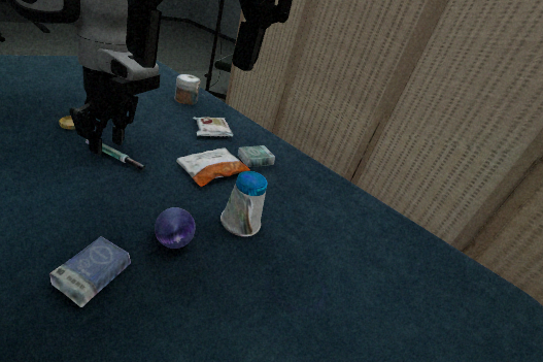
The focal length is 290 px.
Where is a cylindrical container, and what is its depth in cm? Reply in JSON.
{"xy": [187, 95], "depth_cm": 87.8}
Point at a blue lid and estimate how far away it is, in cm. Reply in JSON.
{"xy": [247, 183], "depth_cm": 45.5}
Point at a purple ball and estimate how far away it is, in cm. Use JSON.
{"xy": [174, 221], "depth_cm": 40.7}
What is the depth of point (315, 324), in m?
0.38
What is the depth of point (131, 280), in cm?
37.7
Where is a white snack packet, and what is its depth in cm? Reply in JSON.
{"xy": [205, 125], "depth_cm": 75.1}
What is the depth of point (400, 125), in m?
1.12
